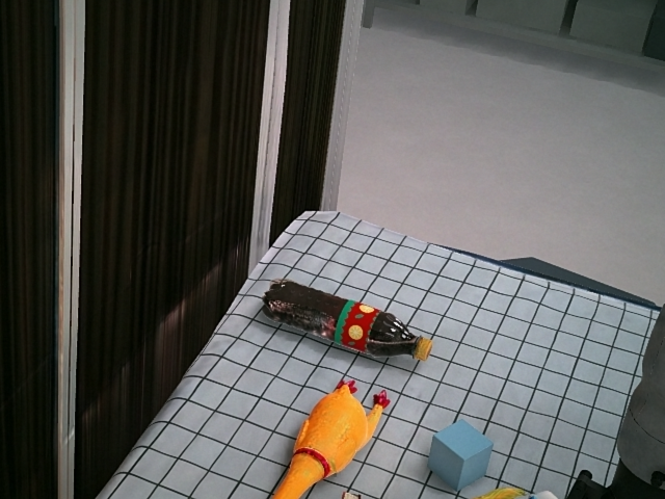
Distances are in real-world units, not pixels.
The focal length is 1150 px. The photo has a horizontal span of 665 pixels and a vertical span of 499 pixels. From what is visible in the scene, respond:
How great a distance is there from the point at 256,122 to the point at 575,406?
731 millimetres

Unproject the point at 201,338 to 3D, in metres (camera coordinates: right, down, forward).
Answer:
(-0.226, 0.153, 1.975)

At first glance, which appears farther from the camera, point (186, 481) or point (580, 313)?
point (580, 313)

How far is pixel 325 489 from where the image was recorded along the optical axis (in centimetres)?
128.5

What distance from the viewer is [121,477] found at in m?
1.26

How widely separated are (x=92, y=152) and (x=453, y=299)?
1.764 feet

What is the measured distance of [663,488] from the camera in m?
0.95

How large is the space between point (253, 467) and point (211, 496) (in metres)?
0.07

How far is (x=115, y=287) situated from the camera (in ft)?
5.53

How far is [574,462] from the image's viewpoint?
4.488 feet

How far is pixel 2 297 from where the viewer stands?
140.4cm

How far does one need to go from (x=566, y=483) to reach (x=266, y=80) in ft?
2.82

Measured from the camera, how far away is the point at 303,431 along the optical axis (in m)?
1.29

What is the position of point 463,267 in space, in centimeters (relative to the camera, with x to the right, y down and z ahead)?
(19.4, 2.7, 169.3)

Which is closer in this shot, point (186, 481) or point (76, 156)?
point (186, 481)

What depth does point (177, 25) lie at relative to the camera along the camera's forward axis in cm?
157.3

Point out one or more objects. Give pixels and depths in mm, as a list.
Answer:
- cola bottle (303,299): 1495 mm
- orange rubber chicken (324,425): 1290 mm
- small light blue block (466,446): 1296 mm

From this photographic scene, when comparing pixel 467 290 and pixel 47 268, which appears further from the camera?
pixel 467 290
